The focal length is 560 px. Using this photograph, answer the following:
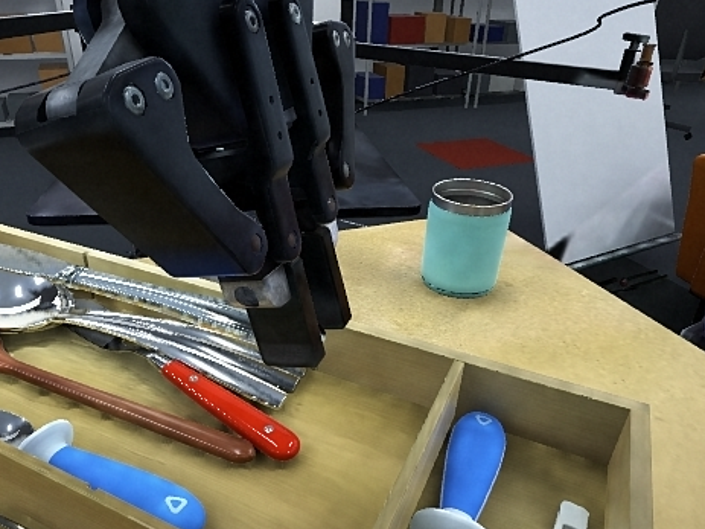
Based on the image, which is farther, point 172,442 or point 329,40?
point 172,442

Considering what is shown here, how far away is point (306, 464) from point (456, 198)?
1.559ft

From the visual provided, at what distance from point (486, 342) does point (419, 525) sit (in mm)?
374

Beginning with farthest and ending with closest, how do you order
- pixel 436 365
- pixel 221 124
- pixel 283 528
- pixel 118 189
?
pixel 436 365 > pixel 283 528 > pixel 221 124 > pixel 118 189

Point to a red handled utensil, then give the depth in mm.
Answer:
(252, 429), 256 mm

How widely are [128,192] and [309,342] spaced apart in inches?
3.01

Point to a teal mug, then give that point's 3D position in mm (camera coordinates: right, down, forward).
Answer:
(457, 264), at (115, 1, 619)

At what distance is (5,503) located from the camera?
22.2cm

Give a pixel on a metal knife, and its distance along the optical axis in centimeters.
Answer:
(3, 256), 24.1 centimeters

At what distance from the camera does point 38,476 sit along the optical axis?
0.646 ft

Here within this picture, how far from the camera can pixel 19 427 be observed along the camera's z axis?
0.821ft

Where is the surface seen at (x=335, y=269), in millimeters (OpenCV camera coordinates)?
(-6, 2, 193)

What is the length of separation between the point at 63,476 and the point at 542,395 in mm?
207

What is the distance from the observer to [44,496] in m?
0.202

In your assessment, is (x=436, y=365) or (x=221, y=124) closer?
(x=221, y=124)

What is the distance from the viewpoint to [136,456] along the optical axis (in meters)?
0.250

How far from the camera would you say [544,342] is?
1.869 ft

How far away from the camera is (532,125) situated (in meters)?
1.979

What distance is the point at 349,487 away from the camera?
242 mm

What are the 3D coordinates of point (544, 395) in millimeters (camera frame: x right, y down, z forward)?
(90, 62, 262)
